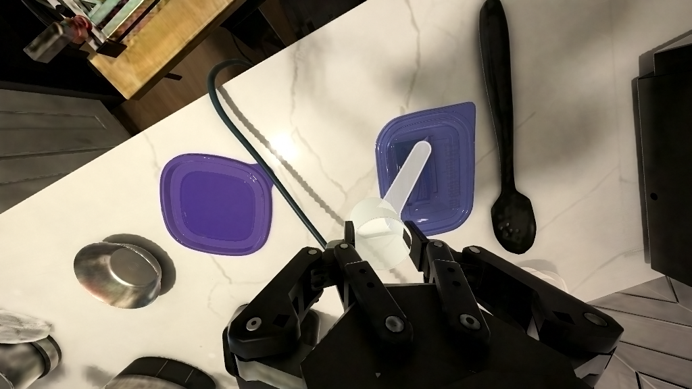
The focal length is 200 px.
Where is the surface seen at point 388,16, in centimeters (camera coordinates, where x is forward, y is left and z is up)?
(26.0, -5.4, 22.6)

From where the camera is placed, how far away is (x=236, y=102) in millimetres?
288

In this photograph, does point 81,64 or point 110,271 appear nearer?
point 110,271

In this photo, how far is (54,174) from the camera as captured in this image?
0.727 metres

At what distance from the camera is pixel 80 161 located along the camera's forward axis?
0.810 meters

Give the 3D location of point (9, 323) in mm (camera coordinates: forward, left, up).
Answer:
(386, 634, -243)

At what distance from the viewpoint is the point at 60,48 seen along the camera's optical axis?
0.368 meters

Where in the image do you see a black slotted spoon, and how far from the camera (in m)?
(513, 213), 0.343 m

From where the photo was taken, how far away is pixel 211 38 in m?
1.026

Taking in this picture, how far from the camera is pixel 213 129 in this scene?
0.298 meters

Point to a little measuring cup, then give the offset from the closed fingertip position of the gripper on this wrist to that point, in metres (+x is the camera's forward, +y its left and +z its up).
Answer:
(376, 216), offset (-0.023, 0.004, 0.014)

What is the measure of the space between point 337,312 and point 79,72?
1.476m

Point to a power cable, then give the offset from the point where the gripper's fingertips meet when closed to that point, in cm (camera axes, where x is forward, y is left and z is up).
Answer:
(240, 138), offset (9.8, 16.4, 10.3)

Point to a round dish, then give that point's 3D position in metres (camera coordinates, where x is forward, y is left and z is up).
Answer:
[113, 275], at (0.371, 0.421, -0.146)

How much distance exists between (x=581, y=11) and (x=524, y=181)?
22.4 centimetres

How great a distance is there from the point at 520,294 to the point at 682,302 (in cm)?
58.5

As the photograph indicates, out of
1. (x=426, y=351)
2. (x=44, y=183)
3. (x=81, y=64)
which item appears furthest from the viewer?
(x=81, y=64)

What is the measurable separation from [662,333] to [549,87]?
17.52 inches

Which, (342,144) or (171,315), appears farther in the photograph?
(171,315)

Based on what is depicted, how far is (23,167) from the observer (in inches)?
26.26

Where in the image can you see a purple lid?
(202, 194)

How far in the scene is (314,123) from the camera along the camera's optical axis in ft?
0.977
